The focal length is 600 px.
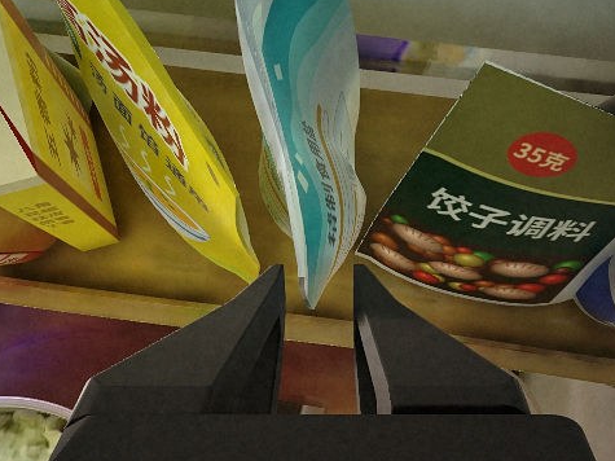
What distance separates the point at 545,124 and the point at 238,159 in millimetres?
166

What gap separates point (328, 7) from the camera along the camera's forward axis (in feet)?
0.583

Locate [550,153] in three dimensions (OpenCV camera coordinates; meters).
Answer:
(0.077, -0.024, 0.186)

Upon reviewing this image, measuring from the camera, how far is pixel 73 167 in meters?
0.234

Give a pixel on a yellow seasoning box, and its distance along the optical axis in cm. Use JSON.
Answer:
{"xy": [5, 130], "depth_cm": 17.9}

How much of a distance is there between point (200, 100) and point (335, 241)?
0.163m

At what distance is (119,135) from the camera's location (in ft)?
0.750

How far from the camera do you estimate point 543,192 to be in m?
0.205

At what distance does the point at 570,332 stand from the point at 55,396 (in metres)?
0.476

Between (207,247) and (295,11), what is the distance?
0.120m

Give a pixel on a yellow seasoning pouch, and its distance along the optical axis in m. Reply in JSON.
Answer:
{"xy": [130, 99], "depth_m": 0.190}

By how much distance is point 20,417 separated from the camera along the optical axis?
51.8 centimetres

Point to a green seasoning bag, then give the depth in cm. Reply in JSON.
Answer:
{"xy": [464, 231], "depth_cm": 23.8}

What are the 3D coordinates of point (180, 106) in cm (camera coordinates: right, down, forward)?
(-2.6, -2.5, 12.4)

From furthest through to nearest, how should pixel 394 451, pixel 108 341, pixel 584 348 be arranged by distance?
pixel 108 341 → pixel 584 348 → pixel 394 451

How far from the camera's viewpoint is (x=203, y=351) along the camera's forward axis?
9.8 cm

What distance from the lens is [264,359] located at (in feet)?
0.475

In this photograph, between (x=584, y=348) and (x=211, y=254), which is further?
(x=584, y=348)

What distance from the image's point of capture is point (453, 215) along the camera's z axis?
9.08 inches

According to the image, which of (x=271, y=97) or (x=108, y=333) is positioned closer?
(x=271, y=97)
